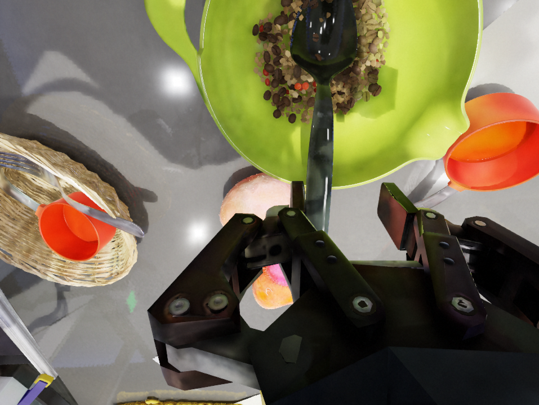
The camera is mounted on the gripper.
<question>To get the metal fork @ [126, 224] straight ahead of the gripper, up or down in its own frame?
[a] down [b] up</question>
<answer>a</answer>
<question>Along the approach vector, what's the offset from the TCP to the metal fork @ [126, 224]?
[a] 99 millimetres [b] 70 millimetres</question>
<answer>a</answer>
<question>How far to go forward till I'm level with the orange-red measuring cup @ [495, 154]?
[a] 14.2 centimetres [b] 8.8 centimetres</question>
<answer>a</answer>
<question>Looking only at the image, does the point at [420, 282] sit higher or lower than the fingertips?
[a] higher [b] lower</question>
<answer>b</answer>
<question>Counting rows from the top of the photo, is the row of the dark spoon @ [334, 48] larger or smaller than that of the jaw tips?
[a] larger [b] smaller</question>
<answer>b</answer>
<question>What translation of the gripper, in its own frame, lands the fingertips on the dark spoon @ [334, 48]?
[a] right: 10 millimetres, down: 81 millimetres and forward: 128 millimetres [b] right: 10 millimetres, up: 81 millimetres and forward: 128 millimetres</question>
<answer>b</answer>
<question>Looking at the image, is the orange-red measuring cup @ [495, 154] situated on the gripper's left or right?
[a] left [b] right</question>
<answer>b</answer>
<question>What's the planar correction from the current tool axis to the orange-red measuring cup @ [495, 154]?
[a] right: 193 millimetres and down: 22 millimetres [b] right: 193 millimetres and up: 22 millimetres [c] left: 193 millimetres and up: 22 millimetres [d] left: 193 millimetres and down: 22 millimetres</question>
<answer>a</answer>
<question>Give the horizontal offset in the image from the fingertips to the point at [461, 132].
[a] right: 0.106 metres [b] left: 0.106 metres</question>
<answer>a</answer>
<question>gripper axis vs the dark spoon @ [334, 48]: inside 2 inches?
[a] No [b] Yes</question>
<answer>a</answer>
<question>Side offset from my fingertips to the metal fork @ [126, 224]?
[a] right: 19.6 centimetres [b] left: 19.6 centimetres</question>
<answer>b</answer>
